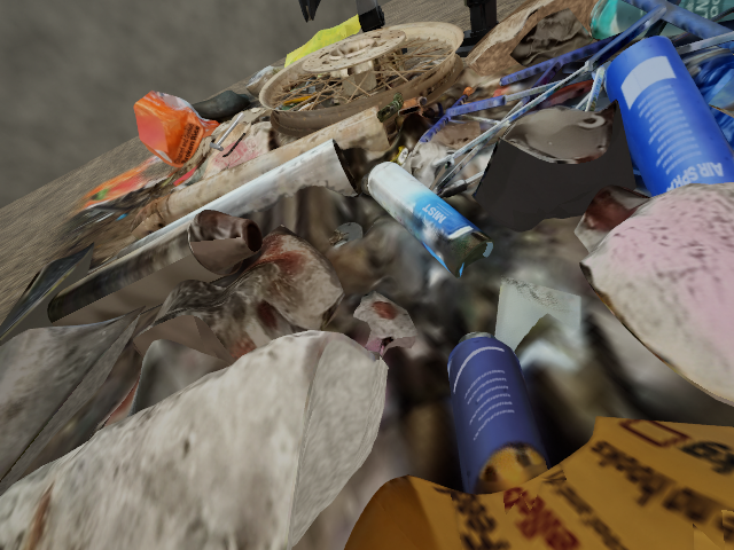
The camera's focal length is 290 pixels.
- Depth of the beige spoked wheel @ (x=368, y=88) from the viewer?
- 68.9 centimeters
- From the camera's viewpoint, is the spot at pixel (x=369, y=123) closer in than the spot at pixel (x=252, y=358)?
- no
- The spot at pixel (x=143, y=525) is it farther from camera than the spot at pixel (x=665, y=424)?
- no
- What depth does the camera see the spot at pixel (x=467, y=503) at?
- 15.0 centimeters
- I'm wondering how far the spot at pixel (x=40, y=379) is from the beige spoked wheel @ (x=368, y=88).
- 77.3 centimeters
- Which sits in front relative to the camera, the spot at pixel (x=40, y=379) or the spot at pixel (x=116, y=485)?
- the spot at pixel (x=116, y=485)
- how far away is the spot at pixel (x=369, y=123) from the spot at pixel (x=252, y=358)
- 45.6 centimeters
